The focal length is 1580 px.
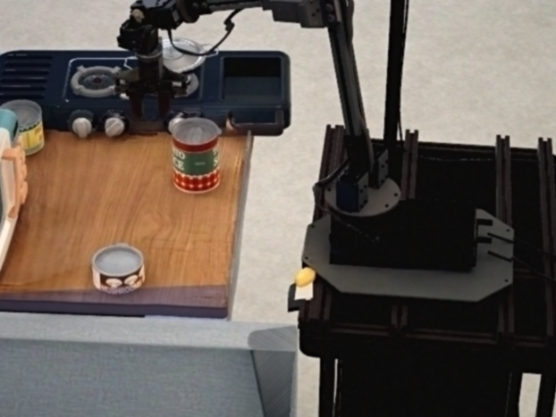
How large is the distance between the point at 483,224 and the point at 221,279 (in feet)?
1.17

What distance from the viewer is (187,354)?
6.096ft

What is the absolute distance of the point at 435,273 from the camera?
2.08m

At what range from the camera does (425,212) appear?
6.874ft

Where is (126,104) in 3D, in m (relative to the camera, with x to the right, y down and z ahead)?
(-0.222, -0.153, 2.317)

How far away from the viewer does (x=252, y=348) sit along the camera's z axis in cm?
178.2

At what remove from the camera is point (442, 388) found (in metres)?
2.44

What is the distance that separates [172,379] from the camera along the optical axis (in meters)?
1.88

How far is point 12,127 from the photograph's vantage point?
6.850 feet

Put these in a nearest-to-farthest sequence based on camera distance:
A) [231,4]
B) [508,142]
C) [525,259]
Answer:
[231,4]
[525,259]
[508,142]

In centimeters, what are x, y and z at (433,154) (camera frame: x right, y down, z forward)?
(23.7, -8.1, 240.0)

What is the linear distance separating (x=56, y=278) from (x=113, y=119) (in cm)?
33.9

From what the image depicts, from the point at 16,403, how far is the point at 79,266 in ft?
0.75

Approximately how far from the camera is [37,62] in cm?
240.7

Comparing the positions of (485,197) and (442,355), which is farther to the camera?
(485,197)

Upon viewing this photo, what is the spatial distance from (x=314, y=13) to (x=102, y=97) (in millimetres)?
520

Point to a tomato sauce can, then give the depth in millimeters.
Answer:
[189,168], 2182 millimeters

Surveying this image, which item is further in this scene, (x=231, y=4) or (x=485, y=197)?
(x=485, y=197)
